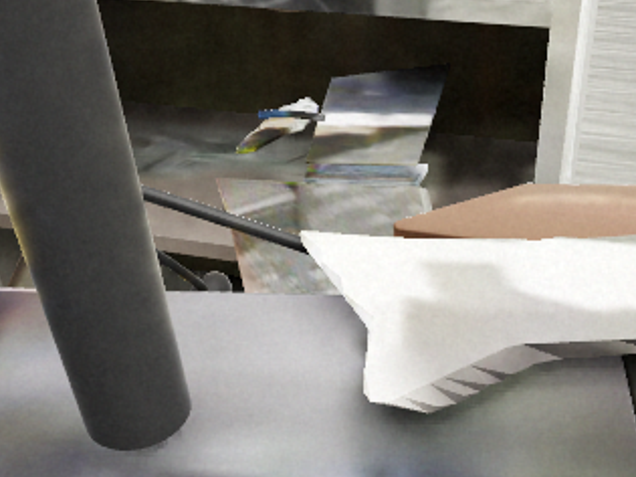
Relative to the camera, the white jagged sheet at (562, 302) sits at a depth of 24.3 centimetres.
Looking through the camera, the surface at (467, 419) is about 23.4 centimetres away.
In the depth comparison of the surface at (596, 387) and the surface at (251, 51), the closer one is the surface at (596, 387).
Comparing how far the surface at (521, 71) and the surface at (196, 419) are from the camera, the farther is the surface at (521, 71).
